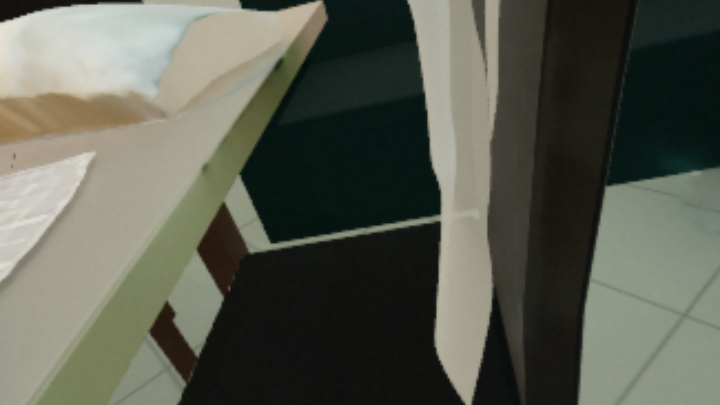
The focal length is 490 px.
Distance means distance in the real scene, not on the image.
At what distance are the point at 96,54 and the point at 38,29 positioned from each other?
7.6 centimetres

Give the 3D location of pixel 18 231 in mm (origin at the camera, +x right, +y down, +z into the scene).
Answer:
(-204, 20, 310)

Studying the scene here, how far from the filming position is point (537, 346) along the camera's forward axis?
0.394 meters

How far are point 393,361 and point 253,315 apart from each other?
240 mm

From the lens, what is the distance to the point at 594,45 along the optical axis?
27.7cm

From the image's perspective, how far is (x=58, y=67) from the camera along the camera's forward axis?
0.474 m

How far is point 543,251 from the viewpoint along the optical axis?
0.347 meters

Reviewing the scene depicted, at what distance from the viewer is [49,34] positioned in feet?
1.593

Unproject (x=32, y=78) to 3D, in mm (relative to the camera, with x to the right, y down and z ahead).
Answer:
(-296, -109, 482)

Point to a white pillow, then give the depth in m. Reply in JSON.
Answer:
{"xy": [167, 43], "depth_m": 0.480}

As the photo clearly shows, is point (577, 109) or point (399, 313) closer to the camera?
point (577, 109)

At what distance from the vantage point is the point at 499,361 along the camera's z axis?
20.40 inches

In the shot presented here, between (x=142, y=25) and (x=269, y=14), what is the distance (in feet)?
0.531

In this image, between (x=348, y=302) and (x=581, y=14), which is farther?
(x=348, y=302)

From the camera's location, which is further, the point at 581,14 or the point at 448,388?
the point at 448,388

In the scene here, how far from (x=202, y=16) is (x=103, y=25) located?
0.091 meters

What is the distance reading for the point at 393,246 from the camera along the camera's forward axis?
75.8cm

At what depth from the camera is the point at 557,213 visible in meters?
0.331
